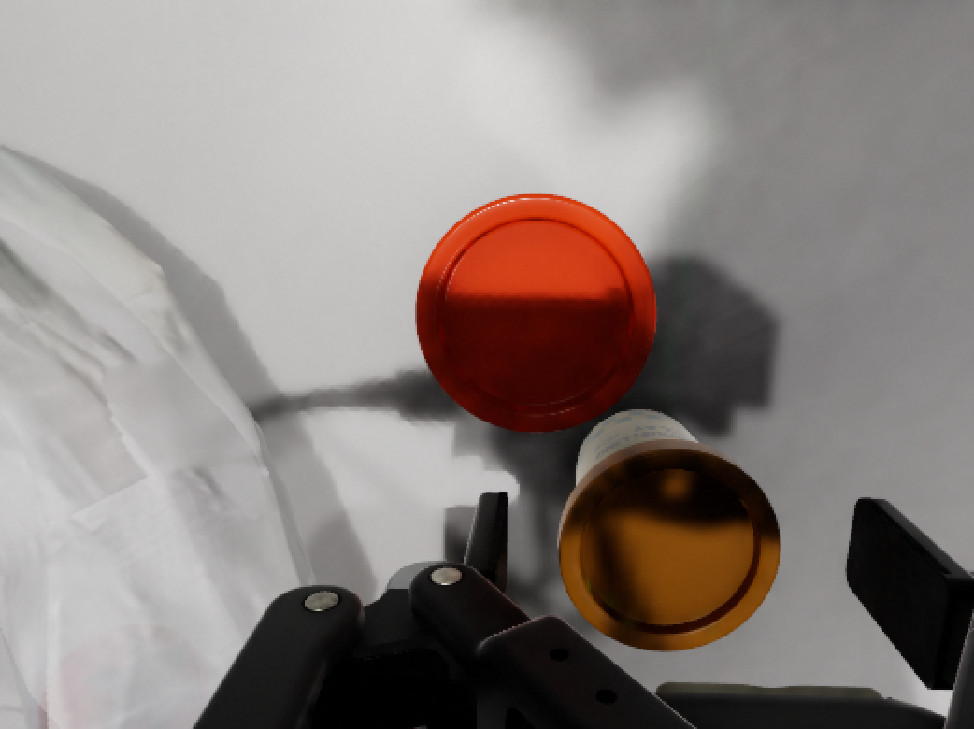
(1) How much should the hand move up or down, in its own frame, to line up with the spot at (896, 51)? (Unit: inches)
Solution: Up 4.4 in
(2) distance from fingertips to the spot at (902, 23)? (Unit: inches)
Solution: Around 5.6 in
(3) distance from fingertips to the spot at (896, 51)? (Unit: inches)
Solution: Around 5.4 in
